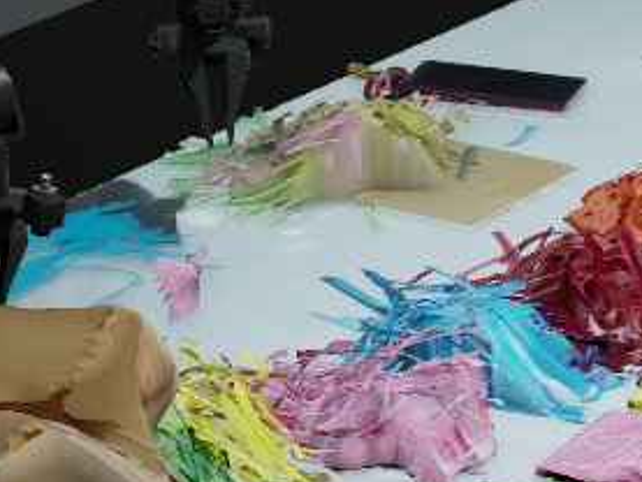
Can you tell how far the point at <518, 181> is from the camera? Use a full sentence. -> The depth of the point at <518, 181> is 3.80 m.
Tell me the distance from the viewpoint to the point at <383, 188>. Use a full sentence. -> As far as I can tell, the point at <383, 188> is 3.79 m from the camera.
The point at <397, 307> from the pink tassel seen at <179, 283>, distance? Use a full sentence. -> The actual distance between the point at <397, 307> and the pink tassel seen at <179, 283> is close to 0.18 m.
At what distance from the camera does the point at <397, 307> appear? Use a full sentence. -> The point at <397, 307> has a depth from the camera of 3.54 m.
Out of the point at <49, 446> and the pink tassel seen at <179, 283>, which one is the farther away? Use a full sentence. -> When the point at <49, 446> and the pink tassel seen at <179, 283> are compared by camera distance, the farther is the pink tassel seen at <179, 283>.
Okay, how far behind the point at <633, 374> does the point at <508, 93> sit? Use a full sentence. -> Relative to the point at <633, 374>, the point at <508, 93> is further back by 0.60 m.
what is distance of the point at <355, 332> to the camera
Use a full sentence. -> The point at <355, 332> is at a depth of 3.50 m.
